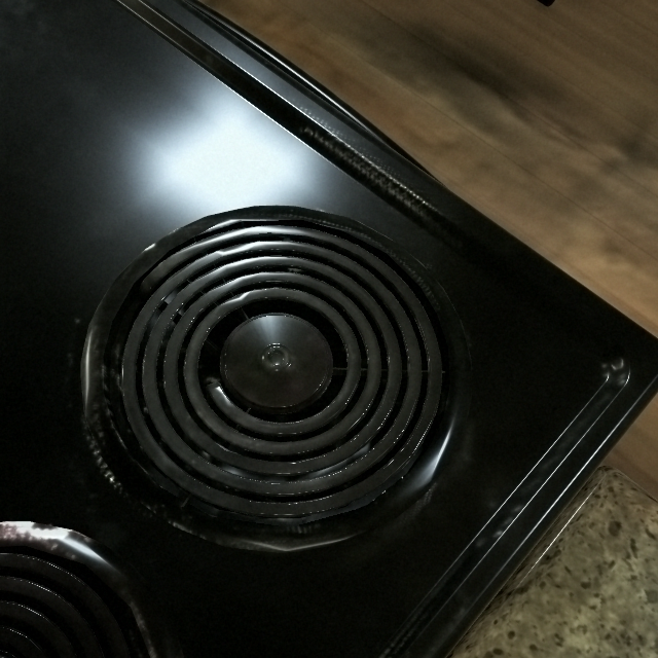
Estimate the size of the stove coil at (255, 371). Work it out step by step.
Real size ≈ 18.4 cm
Edges: (121, 371), (441, 371)
Size in the image = 441 − 121 = 320 px
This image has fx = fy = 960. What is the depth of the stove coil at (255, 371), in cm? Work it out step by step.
Depth = focal length × real size ÷ size in the image = 960 × 18.4 ÷ 320 = 55.2 cm
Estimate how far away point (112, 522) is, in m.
0.514
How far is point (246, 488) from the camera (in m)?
0.513
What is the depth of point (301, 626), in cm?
49.3
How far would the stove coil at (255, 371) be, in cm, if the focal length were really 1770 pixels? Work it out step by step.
Depth = focal length × real size ÷ size in the image = 1770 × 18.4 ÷ 320 = 101.8 cm
